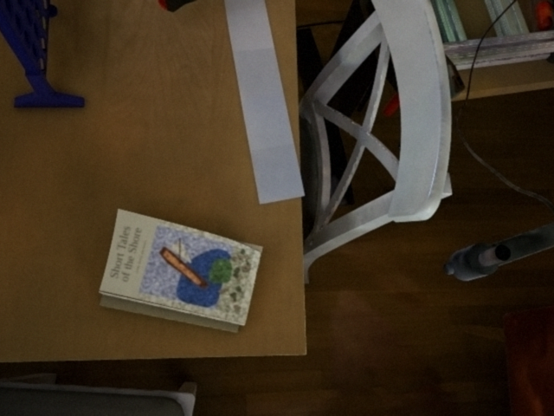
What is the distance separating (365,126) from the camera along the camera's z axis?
0.882 m

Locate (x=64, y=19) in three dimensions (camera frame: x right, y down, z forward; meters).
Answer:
(-0.350, -0.310, 0.810)

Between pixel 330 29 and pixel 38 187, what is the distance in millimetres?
1330

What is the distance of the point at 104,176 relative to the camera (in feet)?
2.447

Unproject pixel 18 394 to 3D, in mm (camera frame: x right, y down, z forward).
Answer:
(-464, 335, 886)

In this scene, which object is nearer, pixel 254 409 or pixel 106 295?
pixel 106 295

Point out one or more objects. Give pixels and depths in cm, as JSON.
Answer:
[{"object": "white chair", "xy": [426, 103], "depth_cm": 70.3}, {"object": "white paper strip", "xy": [271, 156], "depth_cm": 79.2}, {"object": "blue gameboard", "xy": [26, 39], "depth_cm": 68.2}]

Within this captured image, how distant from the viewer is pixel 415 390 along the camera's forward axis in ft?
4.773

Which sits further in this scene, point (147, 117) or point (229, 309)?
point (147, 117)

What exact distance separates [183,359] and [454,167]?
108.9 cm

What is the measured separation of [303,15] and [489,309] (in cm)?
120.5

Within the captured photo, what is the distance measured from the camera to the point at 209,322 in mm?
680

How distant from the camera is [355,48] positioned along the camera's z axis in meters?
0.880

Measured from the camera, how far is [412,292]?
1.538m

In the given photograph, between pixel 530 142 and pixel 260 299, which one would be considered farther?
pixel 530 142

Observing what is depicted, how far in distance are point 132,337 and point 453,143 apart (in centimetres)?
137.8

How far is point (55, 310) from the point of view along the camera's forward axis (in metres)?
0.684

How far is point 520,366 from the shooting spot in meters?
1.184
